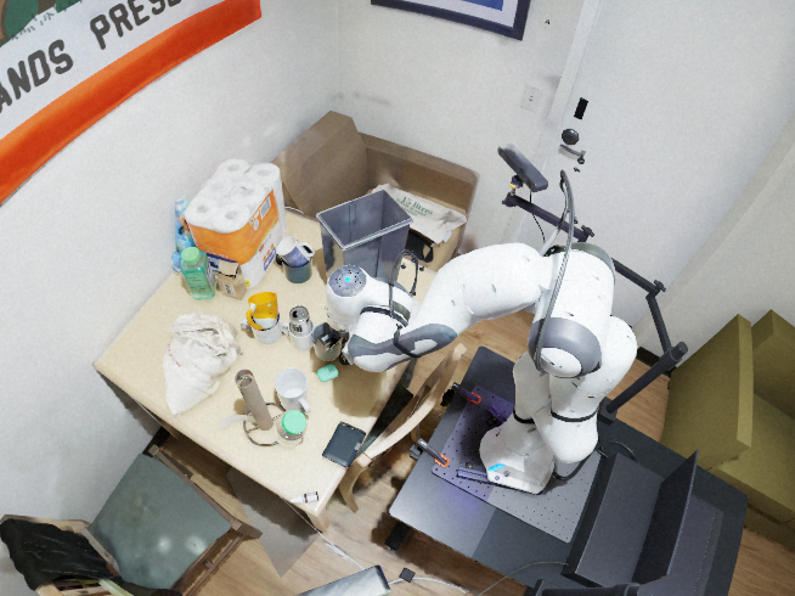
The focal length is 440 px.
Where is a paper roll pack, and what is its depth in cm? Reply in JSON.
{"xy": [248, 191], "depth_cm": 129.7}
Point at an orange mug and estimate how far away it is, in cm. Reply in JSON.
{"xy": [269, 302], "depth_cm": 124.0}
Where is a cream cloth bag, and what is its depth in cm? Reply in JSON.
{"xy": [193, 350], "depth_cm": 120.3}
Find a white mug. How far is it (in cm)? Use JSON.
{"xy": [298, 391], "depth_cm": 127.1}
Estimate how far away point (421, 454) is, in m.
1.18
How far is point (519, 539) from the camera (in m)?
1.04
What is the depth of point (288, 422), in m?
1.04
